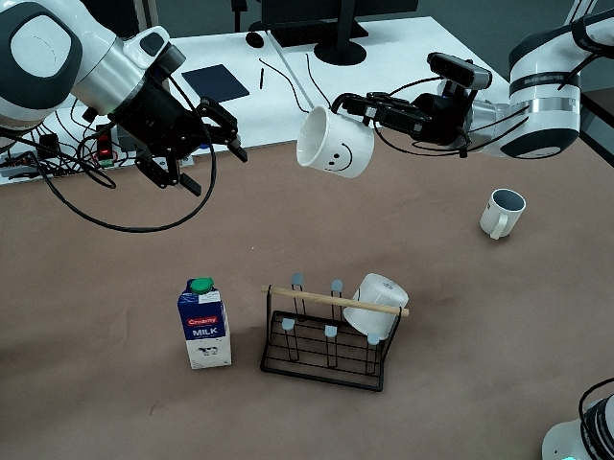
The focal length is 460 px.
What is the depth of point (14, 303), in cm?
94.0
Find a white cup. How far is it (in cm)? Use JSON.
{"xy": [323, 145], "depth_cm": 65.6}
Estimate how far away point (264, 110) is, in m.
1.478
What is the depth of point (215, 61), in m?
1.670
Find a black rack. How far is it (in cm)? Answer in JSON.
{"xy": [330, 331], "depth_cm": 77.2}
